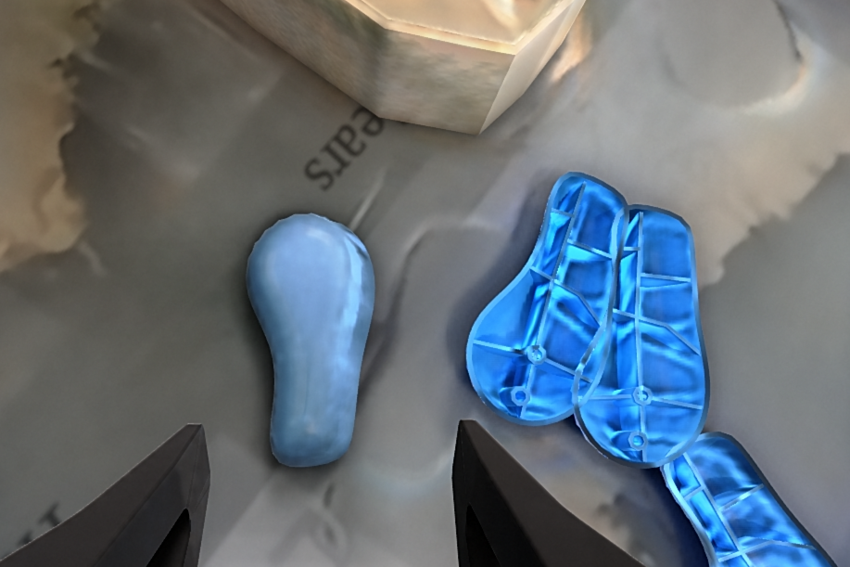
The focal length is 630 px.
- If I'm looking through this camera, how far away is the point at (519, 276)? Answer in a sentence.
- From where the picture was taken, the point at (519, 276) is about 17.7cm away.
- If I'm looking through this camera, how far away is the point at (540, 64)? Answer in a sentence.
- From where the picture was taken, the point at (540, 64) is about 18.5cm away.
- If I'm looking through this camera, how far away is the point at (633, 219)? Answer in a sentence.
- From where the picture was taken, the point at (633, 219) is about 18.4cm away.
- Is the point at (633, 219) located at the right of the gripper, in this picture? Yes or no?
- Yes.
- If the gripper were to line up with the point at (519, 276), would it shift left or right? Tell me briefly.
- The point at (519, 276) lies to the gripper's right.
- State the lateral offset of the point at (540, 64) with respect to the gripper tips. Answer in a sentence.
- The lateral move that lines the hand up with the point at (540, 64) is 5.9cm to the right.
